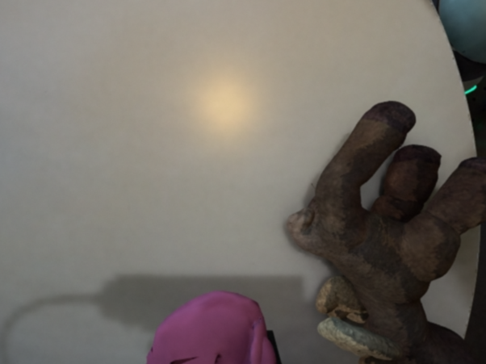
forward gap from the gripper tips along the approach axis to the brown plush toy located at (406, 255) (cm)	2.8
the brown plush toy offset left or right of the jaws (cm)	right by 12.2
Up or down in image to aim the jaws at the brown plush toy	up
